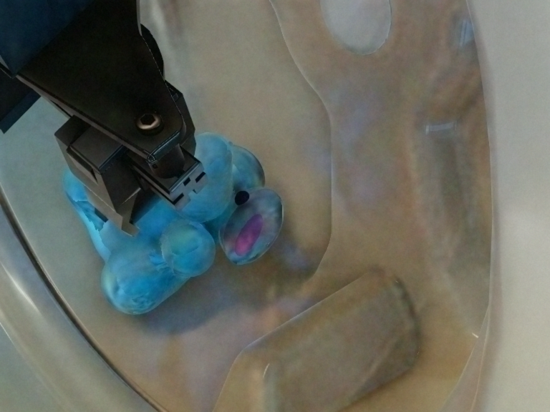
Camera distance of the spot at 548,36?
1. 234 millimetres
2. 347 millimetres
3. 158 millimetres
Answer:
3.
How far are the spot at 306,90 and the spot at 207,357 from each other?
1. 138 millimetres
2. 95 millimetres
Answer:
2.
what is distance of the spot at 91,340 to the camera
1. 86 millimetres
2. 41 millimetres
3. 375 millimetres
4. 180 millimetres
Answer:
3.
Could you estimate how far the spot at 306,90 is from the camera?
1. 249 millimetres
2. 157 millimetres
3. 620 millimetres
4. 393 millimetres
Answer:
4.
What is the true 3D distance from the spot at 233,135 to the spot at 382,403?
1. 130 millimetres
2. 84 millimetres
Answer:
1.
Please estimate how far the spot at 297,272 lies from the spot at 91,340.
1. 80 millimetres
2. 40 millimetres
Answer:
1.
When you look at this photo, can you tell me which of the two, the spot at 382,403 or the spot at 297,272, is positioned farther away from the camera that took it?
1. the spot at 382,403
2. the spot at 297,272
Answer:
2.
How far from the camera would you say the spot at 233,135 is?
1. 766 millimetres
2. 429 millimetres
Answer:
2.
